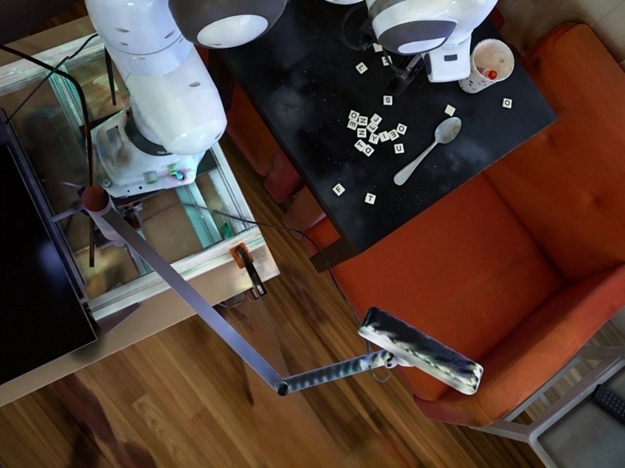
(1) Distance of the point at [250, 48] from the lens?
(A) 7.7 ft (B) 4.5 ft (C) 2.6 ft (D) 1.5 ft
Solution: B
(2) please estimate depth for the silver spoon at [450, 130]
(A) 10.0 ft (B) 4.7 ft
Solution: B
(3) The remote control at [613, 404] is how far from the camera?
(A) 10.0 ft (B) 3.5 ft (C) 5.9 ft (D) 2.0 ft
Solution: C
(4) Looking at this photo, would you say the point at [243, 71] is nearer to the camera than the point at [512, 435]?
(A) Yes (B) No
Solution: A
(5) How far back from the lens is the point at [592, 87]?
(A) 5.1 ft (B) 3.4 ft
Solution: A
